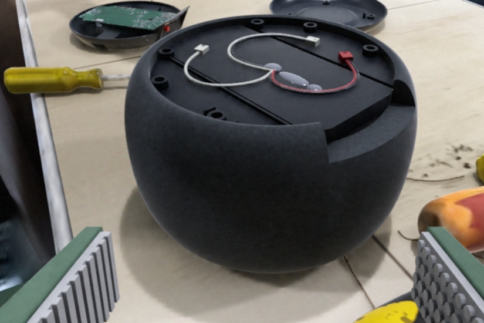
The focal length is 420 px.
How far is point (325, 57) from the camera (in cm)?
23.6
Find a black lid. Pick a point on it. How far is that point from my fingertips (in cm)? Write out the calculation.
Where the fingertips would meet: pixel (264, 241), depth ≈ 13.3 cm
Black lid: pixel (120, 31), depth ≈ 47.4 cm
Forward = object depth − fingertip depth = 47.4 − 13.3 = 34.1 cm
Right of the fingertips ≈ -16.5 cm
Down from the fingertips ≈ -18.0 cm
Distance = √(forward² + right² + down²) = √(34.1² + (-16.5)² + (-18.0)²) = 41.9 cm
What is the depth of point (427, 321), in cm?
10.8
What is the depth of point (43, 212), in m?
1.273
